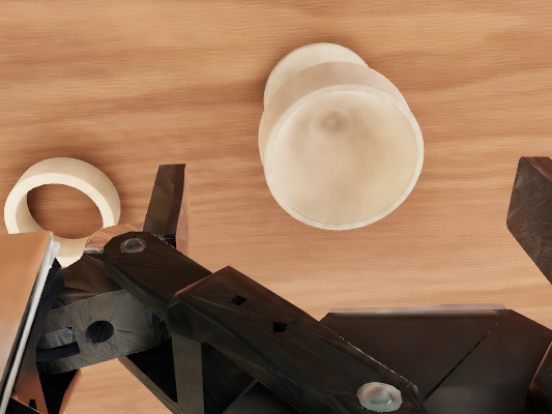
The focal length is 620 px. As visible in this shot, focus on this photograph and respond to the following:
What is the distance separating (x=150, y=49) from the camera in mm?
217

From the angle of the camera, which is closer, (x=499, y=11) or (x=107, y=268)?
(x=107, y=268)

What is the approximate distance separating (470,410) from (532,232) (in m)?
0.083

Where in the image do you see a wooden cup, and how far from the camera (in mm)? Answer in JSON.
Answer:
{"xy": [333, 116], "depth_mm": 204}

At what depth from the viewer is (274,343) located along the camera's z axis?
0.281 ft

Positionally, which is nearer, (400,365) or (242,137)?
(400,365)

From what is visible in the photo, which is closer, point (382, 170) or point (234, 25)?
point (382, 170)

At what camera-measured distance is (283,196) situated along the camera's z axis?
7.24 inches

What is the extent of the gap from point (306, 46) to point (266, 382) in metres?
0.155

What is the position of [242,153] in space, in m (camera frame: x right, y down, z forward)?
(-0.013, -0.021, 0.238)

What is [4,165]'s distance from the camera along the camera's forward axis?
235 mm

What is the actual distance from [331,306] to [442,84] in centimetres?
10.7

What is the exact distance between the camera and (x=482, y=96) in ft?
0.765

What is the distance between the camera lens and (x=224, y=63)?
8.71 inches

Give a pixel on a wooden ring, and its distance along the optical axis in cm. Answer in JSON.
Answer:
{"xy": [13, 211], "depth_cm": 22.7}

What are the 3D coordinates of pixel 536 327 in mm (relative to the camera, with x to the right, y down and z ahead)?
(42, 19, 100)

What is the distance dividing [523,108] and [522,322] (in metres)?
0.156

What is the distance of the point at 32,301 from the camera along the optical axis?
95mm

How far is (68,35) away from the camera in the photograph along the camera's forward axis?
21.3 cm
